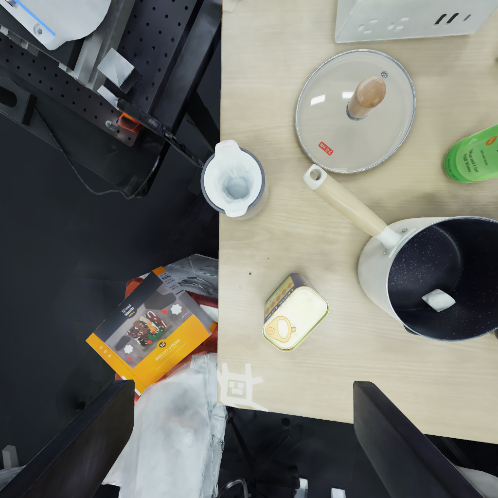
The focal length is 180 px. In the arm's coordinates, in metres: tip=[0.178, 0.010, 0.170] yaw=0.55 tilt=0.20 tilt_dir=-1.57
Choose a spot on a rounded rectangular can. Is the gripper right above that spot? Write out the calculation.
Rounded rectangular can: at (290, 321)
Going straight down, the gripper lands at: (261, 263)
Gap right in the image ≈ 0.044 m
Gap up in the image ≈ -0.064 m
Image right, in the arm's axes = (cos(yaw), sin(yaw)) = (cos(0.55), sin(0.55)) = (0.853, 0.523)
Image up, in the arm's axes = (-sin(yaw), cos(yaw)) = (-0.523, 0.853)
Move = gap right × image right + gap up × image up = 0.044 × (0.853, 0.523) + (-0.064) × (-0.523, 0.853) = (0.071, -0.032) m
Target = tip + move = (0.178, 0.010) + (0.071, -0.032) = (0.249, -0.022) m
Length of the move = √(0.071² + (-0.032)²) = 0.078 m
Lined up (within 0.02 m)? 0.078 ≥ 0.02, so no
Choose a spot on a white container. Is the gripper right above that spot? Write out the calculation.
White container: at (229, 191)
Going straight down, the gripper lands at: (261, 263)
Gap right in the image ≈ -0.052 m
Gap up in the image ≈ 0.123 m
Image right, in the arm's axes = (cos(yaw), sin(yaw)) = (cos(0.55), sin(0.55)) = (0.853, 0.523)
Image up, in the arm's axes = (-sin(yaw), cos(yaw)) = (-0.523, 0.853)
Move = gap right × image right + gap up × image up = -0.052 × (0.853, 0.523) + 0.123 × (-0.523, 0.853) = (-0.109, 0.078) m
Target = tip + move = (0.178, 0.010) + (-0.109, 0.078) = (0.069, 0.088) m
Length of the move = √((-0.109)² + 0.078²) = 0.134 m
Lined up (within 0.02 m)? 0.134 ≥ 0.02, so no
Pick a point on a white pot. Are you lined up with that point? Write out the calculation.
White pot: at (422, 263)
Going straight down, the gripper lands at: (261, 263)
Gap right in the image ≈ 0.266 m
Gap up in the image ≈ 0.008 m
Image right, in the arm's axes = (cos(yaw), sin(yaw)) = (cos(0.55), sin(0.55)) = (0.853, 0.523)
Image up, in the arm's axes = (-sin(yaw), cos(yaw)) = (-0.523, 0.853)
Move = gap right × image right + gap up × image up = 0.266 × (0.853, 0.523) + 0.008 × (-0.523, 0.853) = (0.223, 0.146) m
Target = tip + move = (0.178, 0.010) + (0.223, 0.146) = (0.401, 0.156) m
Length of the move = √(0.223² + 0.146²) = 0.267 m
Lined up (within 0.02 m)? 0.267 ≥ 0.02, so no
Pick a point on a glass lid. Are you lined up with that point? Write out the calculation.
Glass lid: at (339, 113)
Going straight down, the gripper lands at: (261, 263)
Gap right in the image ≈ 0.110 m
Gap up in the image ≈ 0.232 m
Image right, in the arm's axes = (cos(yaw), sin(yaw)) = (cos(0.55), sin(0.55)) = (0.853, 0.523)
Image up, in the arm's axes = (-sin(yaw), cos(yaw)) = (-0.523, 0.853)
Move = gap right × image right + gap up × image up = 0.110 × (0.853, 0.523) + 0.232 × (-0.523, 0.853) = (-0.028, 0.255) m
Target = tip + move = (0.178, 0.010) + (-0.028, 0.255) = (0.150, 0.265) m
Length of the move = √((-0.028)² + 0.255²) = 0.257 m
Lined up (within 0.02 m)? 0.257 ≥ 0.02, so no
